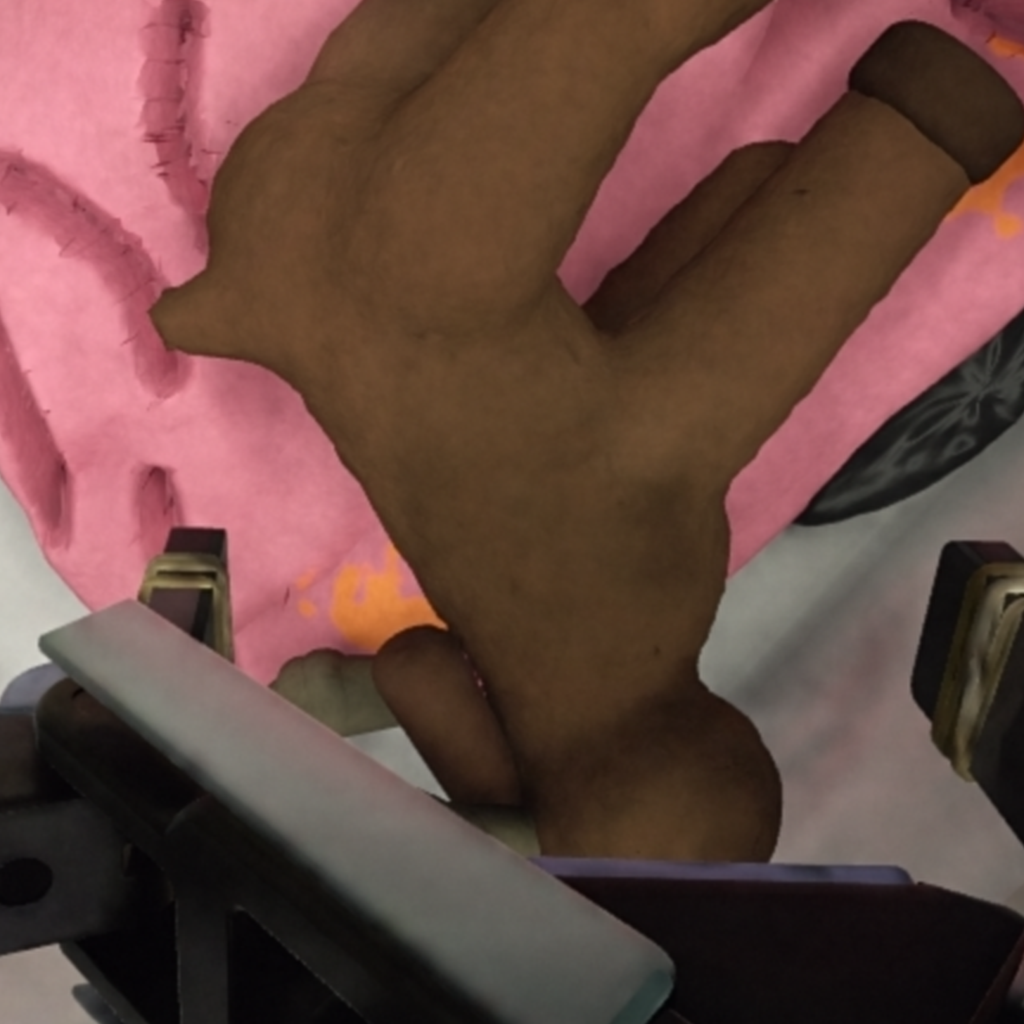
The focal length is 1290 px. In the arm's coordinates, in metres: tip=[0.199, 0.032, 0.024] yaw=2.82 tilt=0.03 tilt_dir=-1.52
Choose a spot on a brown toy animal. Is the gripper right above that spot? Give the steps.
Brown toy animal: pixel (591, 437)
Where the gripper would land: (543, 510)
Error right in the image: about 0.007 m
Error up in the image: about 0.010 m
Image right, in the arm's axes = (cos(yaw), sin(yaw)) = (cos(2.82), sin(2.82)) = (-0.949, 0.316)
Image up, in the arm's axes = (-sin(yaw), cos(yaw)) = (-0.316, -0.949)
Move = error right * image right + error up * image up = 0.007 * (-0.949, 0.316) + 0.010 * (-0.316, -0.949) = (-0.010, -0.007) m
Target = tip + move = (0.199, 0.032) + (-0.010, -0.007) = (0.189, 0.025) m
Distance to move = sqrt((-0.010)^2 + (-0.007)^2) = 0.012 m
Lined up (within 0.02 m)? 0.012 < 0.02, so yes
